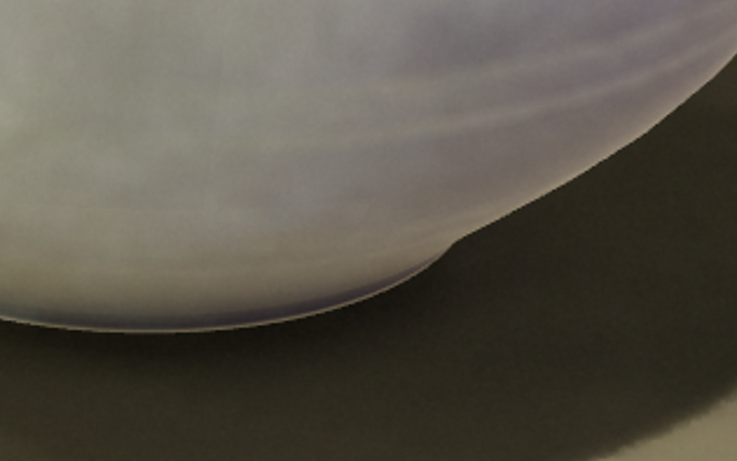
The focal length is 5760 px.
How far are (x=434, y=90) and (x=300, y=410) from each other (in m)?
0.05

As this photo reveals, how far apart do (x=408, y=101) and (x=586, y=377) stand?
5.2 centimetres

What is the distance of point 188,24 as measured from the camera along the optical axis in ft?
1.68

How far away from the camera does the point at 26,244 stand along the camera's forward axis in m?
0.54

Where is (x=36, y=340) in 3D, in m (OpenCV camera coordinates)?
(-0.033, 0.011, 0.569)

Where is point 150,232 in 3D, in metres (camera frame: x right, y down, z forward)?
(-0.020, 0.000, 0.538)

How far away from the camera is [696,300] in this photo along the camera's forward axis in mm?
584

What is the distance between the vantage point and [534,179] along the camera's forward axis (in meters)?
0.55

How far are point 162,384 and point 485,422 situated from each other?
32mm

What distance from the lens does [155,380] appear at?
0.56m

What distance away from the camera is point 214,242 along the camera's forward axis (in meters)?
0.54

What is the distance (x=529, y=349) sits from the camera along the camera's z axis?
572 mm

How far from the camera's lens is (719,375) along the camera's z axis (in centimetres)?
56.9

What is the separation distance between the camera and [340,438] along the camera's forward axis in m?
0.55

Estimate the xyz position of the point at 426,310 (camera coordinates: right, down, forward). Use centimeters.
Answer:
(0.6, 0.8, 57.9)
